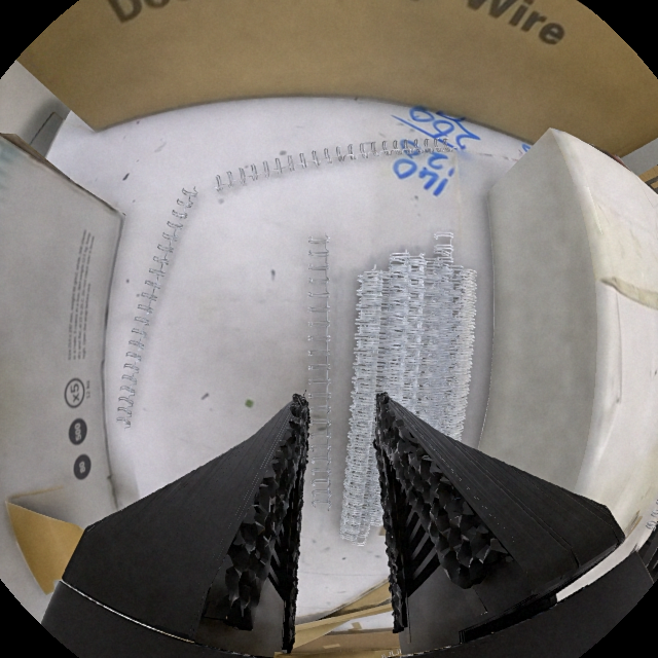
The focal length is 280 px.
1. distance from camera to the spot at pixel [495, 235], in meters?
0.167 m from the camera.
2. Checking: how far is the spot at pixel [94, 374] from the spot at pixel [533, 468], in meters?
0.278 m or so.
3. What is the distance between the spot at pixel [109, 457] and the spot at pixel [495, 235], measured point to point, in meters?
0.334 m or so.
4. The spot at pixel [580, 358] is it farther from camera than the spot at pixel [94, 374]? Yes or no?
no
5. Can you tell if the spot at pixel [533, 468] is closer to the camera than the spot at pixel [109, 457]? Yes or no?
yes
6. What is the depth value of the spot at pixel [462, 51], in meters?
I'd estimate 0.104 m.
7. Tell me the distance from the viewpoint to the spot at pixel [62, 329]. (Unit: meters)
Roughly 0.119 m.
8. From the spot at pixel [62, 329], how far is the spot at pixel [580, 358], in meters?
0.272 m
